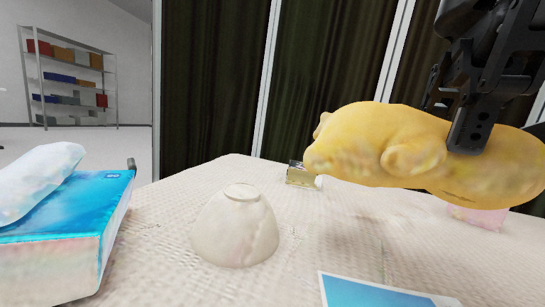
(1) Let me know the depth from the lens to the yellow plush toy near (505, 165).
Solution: 132 mm
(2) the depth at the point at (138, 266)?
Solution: 160 mm
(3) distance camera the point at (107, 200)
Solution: 162 mm
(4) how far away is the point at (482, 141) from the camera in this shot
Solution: 131 mm
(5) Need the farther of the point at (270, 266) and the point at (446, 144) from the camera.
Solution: The point at (270, 266)
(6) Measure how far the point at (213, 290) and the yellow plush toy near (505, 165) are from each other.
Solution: 261 mm
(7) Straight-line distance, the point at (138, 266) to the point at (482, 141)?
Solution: 314 mm
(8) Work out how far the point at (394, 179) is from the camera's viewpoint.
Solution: 165 mm
